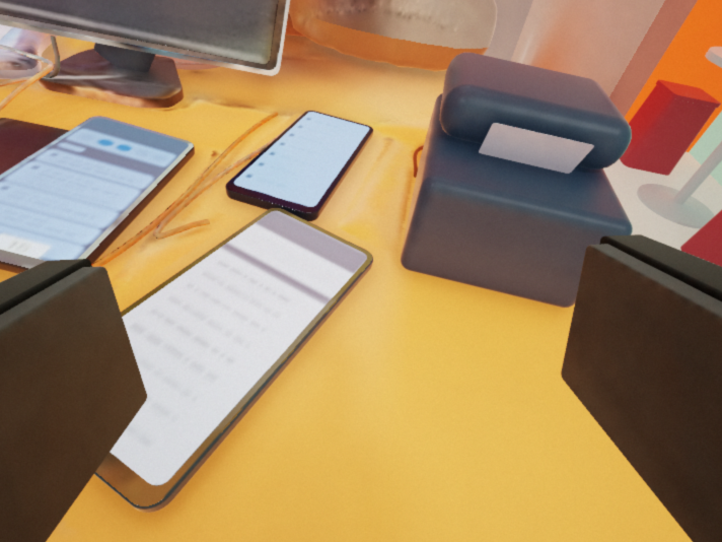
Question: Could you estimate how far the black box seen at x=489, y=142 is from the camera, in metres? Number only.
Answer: 0.228

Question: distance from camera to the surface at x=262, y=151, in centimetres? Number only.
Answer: 32.7

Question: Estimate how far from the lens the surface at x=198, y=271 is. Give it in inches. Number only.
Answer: 8.8

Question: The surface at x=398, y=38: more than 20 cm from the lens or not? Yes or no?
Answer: Yes

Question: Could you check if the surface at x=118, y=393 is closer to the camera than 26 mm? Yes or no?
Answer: No

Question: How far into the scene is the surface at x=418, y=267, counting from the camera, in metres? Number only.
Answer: 0.250

